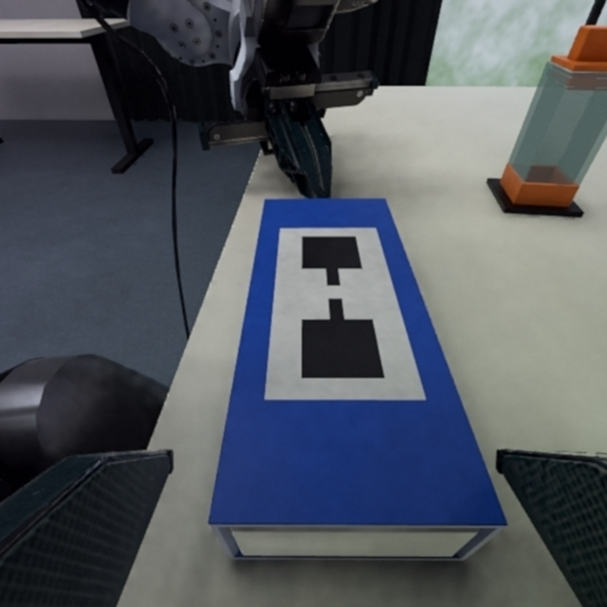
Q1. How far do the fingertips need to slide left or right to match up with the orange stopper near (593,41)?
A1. right: 5.6 in

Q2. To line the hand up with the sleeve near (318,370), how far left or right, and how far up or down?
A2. left: 0.1 in, up: 0.7 in

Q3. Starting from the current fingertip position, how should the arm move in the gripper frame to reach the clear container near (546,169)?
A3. right: 5.6 in, up: 4.5 in, forward: 5.3 in

